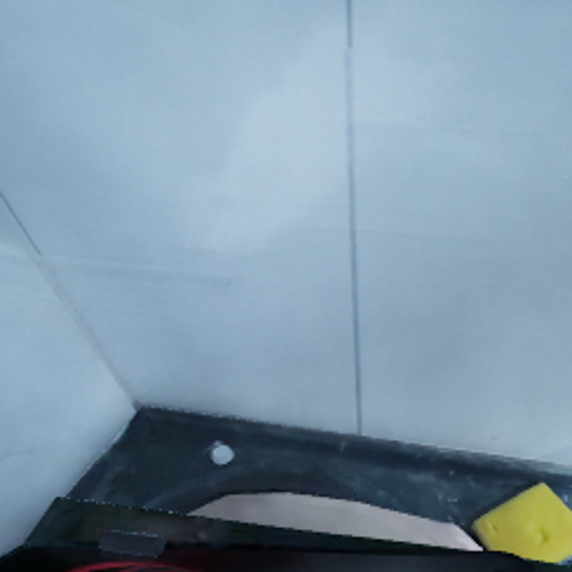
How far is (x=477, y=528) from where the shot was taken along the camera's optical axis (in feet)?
0.90

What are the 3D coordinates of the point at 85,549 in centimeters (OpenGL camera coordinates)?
(-5.7, -8.2, -9.7)

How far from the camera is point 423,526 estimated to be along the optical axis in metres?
0.24

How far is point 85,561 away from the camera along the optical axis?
0.10 metres

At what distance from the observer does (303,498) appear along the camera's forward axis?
354mm

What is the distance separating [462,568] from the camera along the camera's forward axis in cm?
6.9

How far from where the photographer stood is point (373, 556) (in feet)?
0.24

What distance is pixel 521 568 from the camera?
2.38 inches

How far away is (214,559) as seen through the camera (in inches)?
3.49

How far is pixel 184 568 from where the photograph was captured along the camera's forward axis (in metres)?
0.10
